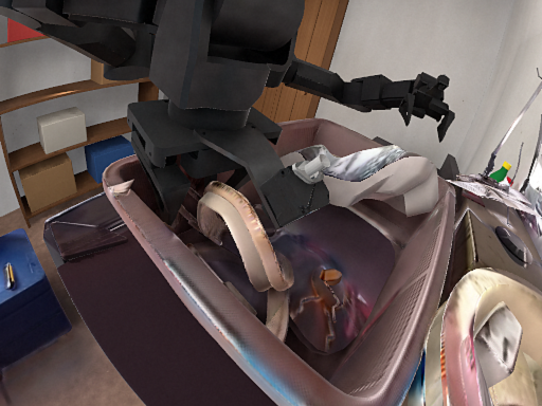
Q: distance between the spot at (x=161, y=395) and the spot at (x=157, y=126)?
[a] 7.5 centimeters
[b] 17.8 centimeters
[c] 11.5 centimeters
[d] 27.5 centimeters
b
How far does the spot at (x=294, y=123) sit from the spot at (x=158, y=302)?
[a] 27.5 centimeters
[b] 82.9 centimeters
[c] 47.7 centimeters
a
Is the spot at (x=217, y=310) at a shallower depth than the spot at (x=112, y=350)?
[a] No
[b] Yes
b
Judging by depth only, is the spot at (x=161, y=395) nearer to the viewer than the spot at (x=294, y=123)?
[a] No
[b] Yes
b
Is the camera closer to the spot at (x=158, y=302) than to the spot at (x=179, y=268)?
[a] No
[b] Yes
a
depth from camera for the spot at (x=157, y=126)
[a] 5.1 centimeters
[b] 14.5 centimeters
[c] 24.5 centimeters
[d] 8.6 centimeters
b
